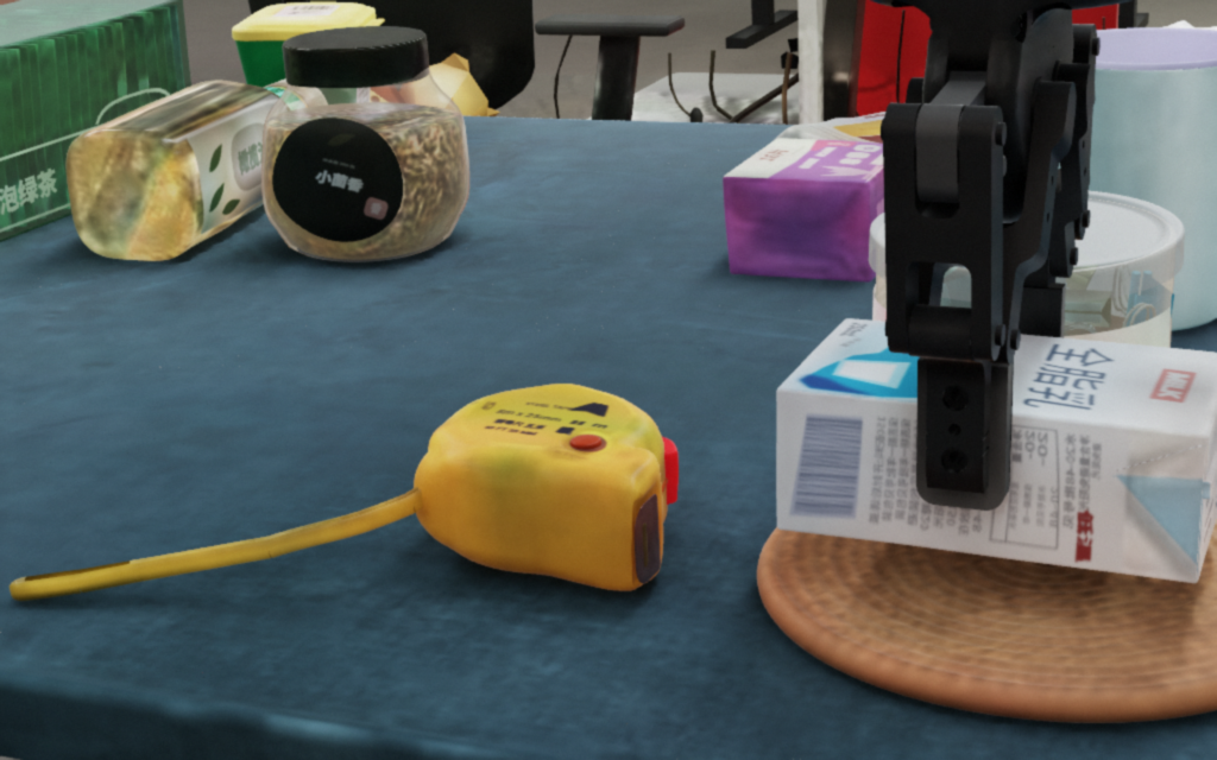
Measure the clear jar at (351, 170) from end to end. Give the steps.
Actual size ~ 9.4 cm
Edge pixels: (261, 181), (468, 156)
Apparent size = sqrt((468 - 261)**2 + (181 - 156)**2) = 209 px
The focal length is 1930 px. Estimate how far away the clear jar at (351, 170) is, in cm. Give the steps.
Depth = focal length * actual size / apparent size = 1930 * 9.4 / 209 = 86.8 cm
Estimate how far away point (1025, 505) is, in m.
0.477
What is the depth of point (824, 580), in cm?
51.7
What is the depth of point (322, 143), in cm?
84.7
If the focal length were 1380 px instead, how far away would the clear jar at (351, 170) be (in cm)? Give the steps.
Depth = focal length * actual size / apparent size = 1380 * 9.4 / 209 = 62.1 cm
